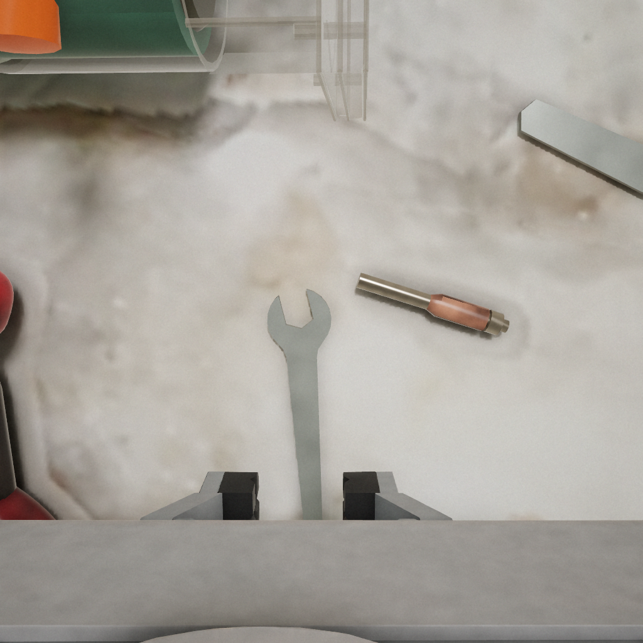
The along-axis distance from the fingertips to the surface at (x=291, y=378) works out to 6.6 cm.
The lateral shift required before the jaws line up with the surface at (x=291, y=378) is 0.6 cm to the left.
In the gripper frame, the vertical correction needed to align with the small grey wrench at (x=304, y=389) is 1.3 cm up.
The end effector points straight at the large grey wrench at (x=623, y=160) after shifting 11.8 cm to the right and 10.1 cm up.
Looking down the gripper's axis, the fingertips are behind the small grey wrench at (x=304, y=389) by 6.6 cm.
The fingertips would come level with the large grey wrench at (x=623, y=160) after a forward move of 6.5 cm.
